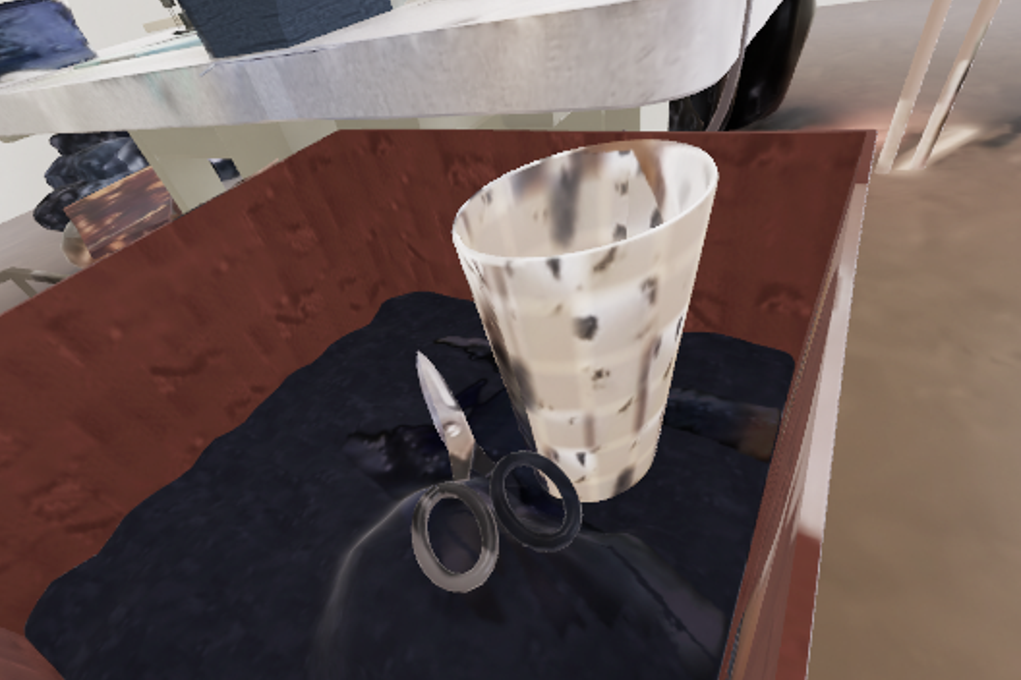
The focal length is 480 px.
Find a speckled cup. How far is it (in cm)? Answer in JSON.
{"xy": [594, 375], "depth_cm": 17.7}
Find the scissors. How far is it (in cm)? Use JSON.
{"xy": [457, 443], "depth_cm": 21.7}
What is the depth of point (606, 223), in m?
0.219
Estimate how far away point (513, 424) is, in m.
0.311
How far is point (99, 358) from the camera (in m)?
0.280
